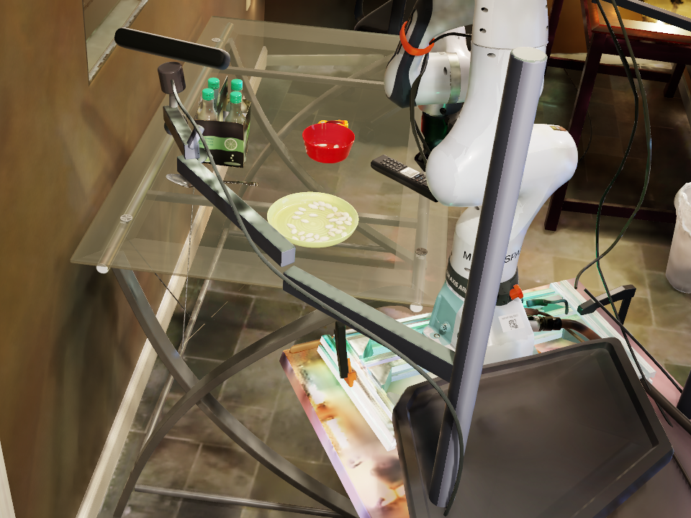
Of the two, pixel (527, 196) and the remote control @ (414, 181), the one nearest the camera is pixel (527, 196).
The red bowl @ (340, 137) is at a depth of 2.22m.
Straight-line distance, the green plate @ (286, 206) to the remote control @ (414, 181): 0.29m.
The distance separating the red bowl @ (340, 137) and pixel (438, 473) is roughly 1.17m.
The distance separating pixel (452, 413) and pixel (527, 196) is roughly 0.51m.
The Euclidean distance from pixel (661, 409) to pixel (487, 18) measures 0.72m.
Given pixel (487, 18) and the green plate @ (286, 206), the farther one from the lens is the green plate @ (286, 206).
